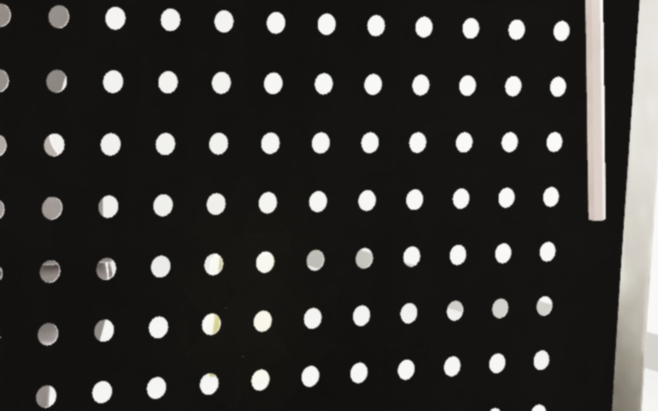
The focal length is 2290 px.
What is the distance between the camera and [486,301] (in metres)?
0.652

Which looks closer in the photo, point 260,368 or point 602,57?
point 602,57

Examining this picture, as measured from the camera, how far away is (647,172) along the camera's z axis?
66.7cm

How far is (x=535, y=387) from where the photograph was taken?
26.18 inches

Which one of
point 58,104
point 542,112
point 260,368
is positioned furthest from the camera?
point 542,112

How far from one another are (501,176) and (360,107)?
0.175 ft

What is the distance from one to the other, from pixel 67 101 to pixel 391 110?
0.100 m

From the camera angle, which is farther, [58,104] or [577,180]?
[577,180]

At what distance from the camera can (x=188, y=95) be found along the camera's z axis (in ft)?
1.935

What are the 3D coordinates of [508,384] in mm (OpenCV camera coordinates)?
(52, 52, 659)

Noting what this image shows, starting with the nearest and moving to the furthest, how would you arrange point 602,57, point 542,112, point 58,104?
point 602,57
point 58,104
point 542,112

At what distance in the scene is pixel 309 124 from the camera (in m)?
0.612

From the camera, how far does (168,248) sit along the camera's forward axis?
59.2cm

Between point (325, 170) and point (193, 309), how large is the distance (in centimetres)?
5.3

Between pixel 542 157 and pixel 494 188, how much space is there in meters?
0.019

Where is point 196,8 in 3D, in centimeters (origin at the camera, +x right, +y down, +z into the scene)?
(-3.4, -5.1, 58.8)

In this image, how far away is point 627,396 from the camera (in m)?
0.676

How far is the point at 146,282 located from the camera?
58.9 centimetres

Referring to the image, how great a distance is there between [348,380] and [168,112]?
0.312 feet

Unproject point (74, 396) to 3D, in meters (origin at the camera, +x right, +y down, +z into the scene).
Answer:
(-0.065, 0.049, 0.581)

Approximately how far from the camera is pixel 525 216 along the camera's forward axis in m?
0.656

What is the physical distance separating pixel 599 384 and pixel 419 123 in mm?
105

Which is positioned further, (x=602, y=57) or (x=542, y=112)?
(x=542, y=112)
